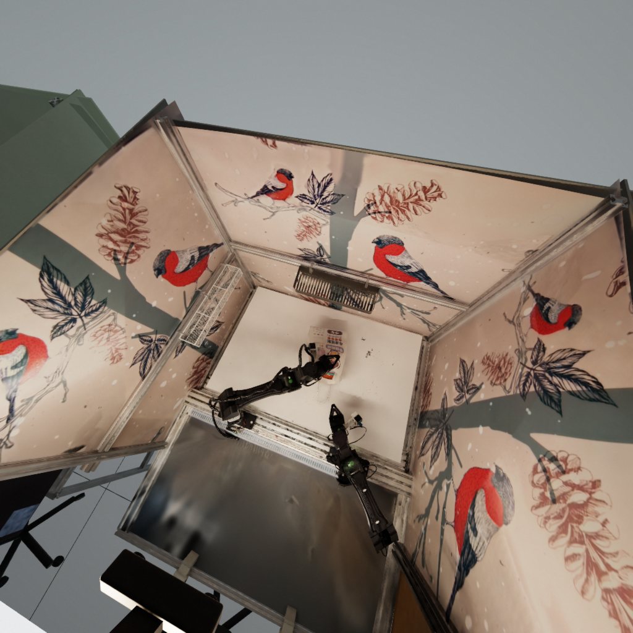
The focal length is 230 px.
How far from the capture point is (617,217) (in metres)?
0.502

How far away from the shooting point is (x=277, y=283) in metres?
1.479

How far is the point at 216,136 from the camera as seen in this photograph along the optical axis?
717mm

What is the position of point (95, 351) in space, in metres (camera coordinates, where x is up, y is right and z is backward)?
(-0.114, -0.719, -0.744)

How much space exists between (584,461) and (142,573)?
0.736 m

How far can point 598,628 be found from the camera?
34.0cm

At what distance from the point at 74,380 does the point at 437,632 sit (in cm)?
126.3

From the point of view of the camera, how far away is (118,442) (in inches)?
36.57

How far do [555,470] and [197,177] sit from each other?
4.318 feet

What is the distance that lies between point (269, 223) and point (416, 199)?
59.4 cm

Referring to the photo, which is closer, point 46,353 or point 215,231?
point 46,353

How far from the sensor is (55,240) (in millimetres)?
580

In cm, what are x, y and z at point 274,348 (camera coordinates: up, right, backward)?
(-19.5, -25.4, -137.5)

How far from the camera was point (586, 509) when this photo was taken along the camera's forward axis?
0.393 metres

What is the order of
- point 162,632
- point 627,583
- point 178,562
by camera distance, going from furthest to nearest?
point 162,632
point 178,562
point 627,583

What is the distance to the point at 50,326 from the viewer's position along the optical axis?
616 mm

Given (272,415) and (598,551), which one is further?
(272,415)

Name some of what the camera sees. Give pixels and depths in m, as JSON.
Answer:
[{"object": "dark hanging basket", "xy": [365, 287], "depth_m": 1.079}]
